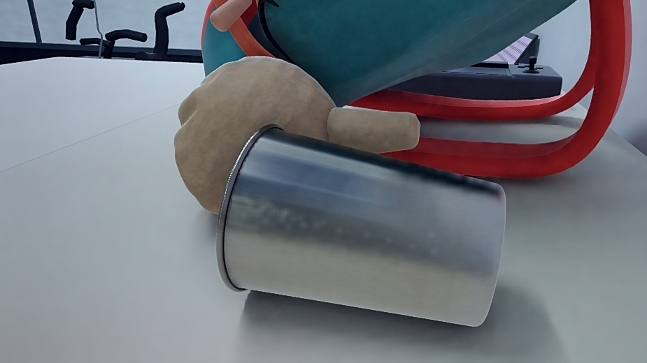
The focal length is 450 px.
the silver metal cup max extent ... 0.083 meters
the silver metal cup width, estimated ... 0.049 meters
the silver metal cup depth from viewpoint ... 0.131 meters
